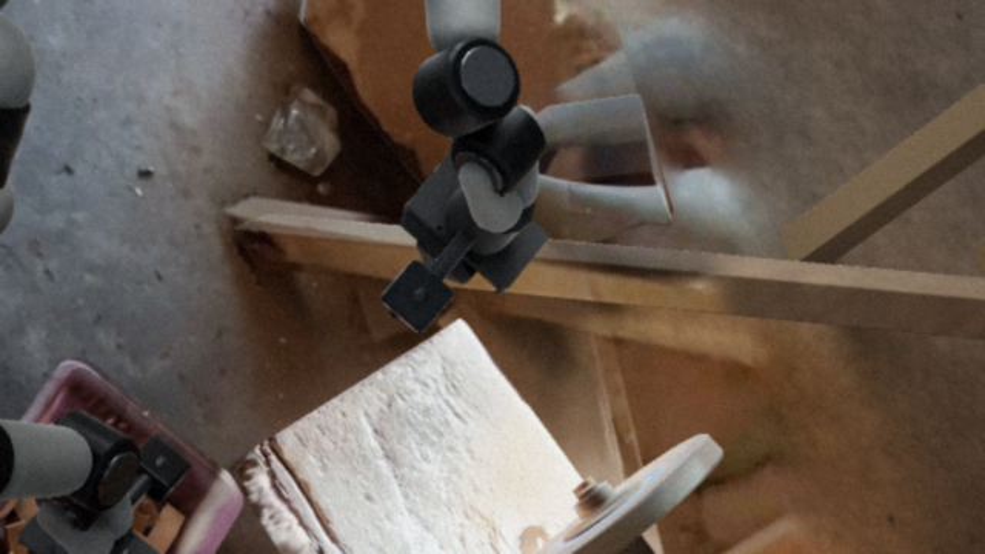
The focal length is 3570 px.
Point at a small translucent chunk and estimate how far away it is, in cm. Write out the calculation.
Position in the image: (300, 145)
Opposite edges: (283, 117), (339, 149)
Size in the image = sqrt((339 - 283)**2 + (149 - 117)**2) = 64 px
Physical size ~ 6.7 cm
Depth = focal length * physical size / size in the image = 3570 * 6.7 / 64 = 373.7 cm
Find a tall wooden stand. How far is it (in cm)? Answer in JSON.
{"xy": [651, 279], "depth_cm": 318.3}
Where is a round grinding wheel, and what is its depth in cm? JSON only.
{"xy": [631, 502], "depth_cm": 259.3}
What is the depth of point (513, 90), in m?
2.639
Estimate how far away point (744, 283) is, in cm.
313.6
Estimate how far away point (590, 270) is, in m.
3.213
